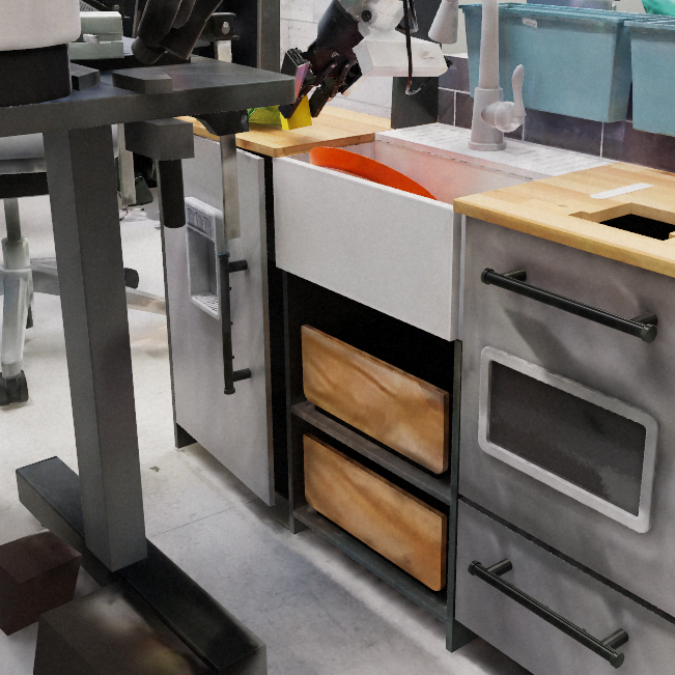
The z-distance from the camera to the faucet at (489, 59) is 1.3 m.
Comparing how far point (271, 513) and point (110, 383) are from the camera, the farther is point (271, 513).
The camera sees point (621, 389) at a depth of 1.0 m.
